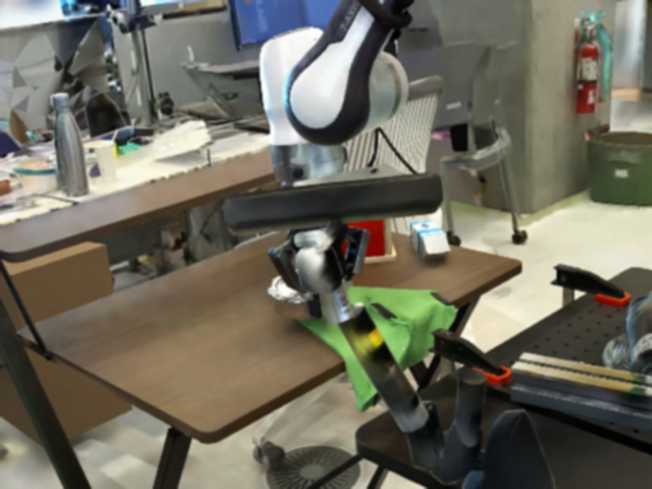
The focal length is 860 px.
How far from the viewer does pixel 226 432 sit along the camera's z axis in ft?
3.104

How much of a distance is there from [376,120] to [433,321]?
1.107 feet

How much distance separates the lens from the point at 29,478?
6.947ft

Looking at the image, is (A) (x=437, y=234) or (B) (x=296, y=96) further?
(A) (x=437, y=234)

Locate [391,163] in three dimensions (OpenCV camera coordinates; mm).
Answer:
(150, -185, 1976)

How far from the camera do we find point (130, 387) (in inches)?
41.07

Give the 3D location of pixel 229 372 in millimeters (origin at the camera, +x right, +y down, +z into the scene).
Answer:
(-118, 157, 1062)

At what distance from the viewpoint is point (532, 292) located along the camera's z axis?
2979mm

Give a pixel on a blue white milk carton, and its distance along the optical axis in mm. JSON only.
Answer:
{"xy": [425, 243], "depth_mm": 1362}

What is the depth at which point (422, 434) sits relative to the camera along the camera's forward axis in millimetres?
736

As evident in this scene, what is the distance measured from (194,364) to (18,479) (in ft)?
4.124

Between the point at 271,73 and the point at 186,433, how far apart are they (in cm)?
42.8

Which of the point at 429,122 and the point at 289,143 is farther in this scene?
the point at 429,122

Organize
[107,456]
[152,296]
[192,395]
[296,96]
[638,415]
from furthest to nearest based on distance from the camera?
[107,456] → [152,296] → [192,395] → [296,96] → [638,415]

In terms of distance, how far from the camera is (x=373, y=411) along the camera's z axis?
230.7cm

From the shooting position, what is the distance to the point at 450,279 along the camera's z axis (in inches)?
50.96

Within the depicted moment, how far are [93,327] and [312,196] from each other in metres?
0.648

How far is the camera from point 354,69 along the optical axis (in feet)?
2.940
